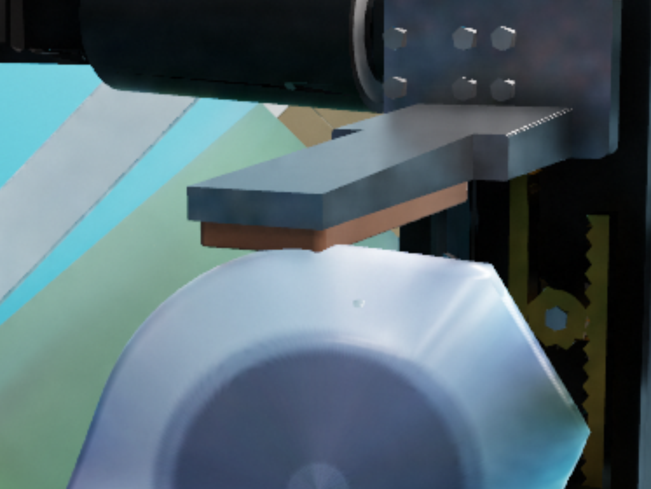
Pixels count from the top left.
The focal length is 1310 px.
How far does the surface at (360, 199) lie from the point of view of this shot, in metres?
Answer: 0.142 metres
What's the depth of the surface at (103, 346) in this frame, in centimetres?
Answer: 95.2 centimetres
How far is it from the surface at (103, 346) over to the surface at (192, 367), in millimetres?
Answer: 833 millimetres
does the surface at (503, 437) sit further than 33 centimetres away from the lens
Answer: no
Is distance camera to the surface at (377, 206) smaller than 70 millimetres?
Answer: no
